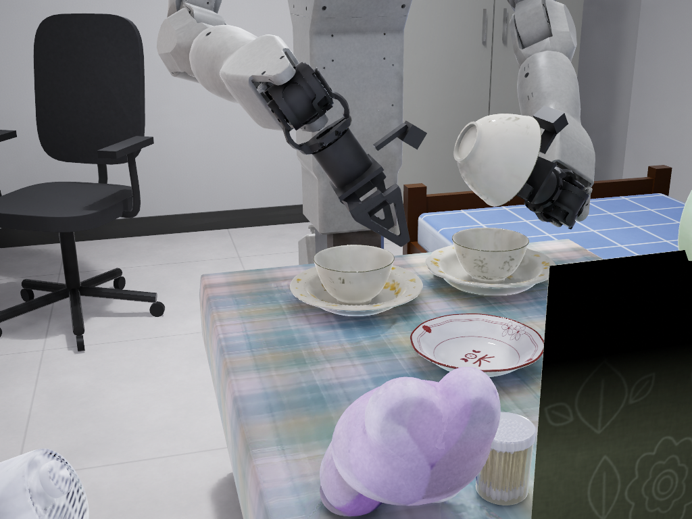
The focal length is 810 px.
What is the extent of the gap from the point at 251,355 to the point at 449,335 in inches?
11.24

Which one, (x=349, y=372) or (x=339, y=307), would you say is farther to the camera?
(x=339, y=307)

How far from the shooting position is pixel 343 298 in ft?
4.20

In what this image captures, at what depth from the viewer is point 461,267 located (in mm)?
1458

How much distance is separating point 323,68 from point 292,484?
89.7cm

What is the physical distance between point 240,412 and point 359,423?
1.102ft

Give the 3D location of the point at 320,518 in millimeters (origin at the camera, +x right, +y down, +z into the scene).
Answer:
(-25, 258, 807)

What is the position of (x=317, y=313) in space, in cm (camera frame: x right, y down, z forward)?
(-4.6, 8.7, 129.0)

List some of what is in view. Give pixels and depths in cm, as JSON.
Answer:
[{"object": "purple plush toy", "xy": [411, 454], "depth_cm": 67.9}, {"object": "clear cotton swab container", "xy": [511, 472], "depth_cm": 80.7}, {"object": "white plate", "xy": [496, 357], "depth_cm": 112.6}, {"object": "flowered bowl", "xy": [485, 142], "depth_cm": 104.5}]

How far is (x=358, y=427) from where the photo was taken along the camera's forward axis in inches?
27.62

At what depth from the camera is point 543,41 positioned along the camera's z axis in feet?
4.79

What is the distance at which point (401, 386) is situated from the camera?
0.67 metres

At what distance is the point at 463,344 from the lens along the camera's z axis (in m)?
1.17

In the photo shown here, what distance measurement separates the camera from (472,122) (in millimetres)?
1074

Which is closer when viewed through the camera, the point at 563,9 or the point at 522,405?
the point at 522,405

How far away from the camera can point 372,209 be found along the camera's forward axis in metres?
0.99

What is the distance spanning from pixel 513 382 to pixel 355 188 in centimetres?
33.6

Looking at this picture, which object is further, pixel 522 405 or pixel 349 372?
pixel 349 372
